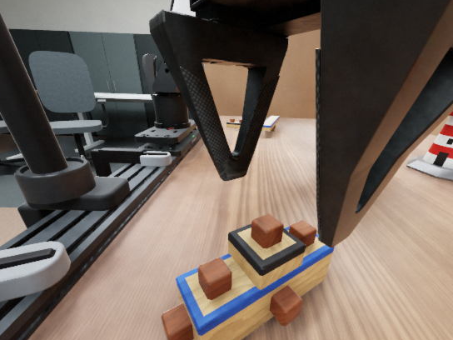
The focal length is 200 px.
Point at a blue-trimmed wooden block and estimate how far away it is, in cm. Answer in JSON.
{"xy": [216, 287], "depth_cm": 9.5}
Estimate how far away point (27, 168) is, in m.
0.18
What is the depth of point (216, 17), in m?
0.09
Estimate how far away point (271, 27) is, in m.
0.10
